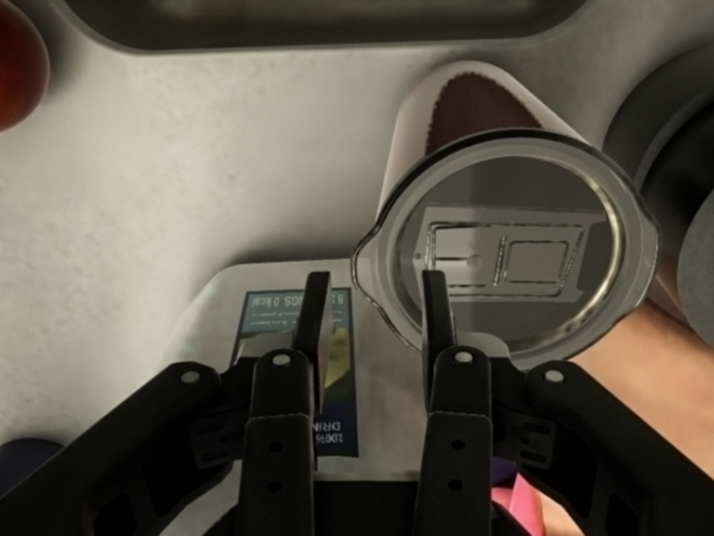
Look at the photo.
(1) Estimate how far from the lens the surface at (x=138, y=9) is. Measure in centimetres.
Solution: Around 41 cm
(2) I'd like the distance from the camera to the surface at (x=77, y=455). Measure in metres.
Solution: Around 0.12 m
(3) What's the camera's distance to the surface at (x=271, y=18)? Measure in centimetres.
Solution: Around 43 cm
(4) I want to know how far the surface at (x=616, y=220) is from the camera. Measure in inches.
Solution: Around 8 in
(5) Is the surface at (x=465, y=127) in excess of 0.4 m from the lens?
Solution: No
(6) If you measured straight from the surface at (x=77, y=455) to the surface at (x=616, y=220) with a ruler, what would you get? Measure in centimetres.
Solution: Around 16 cm
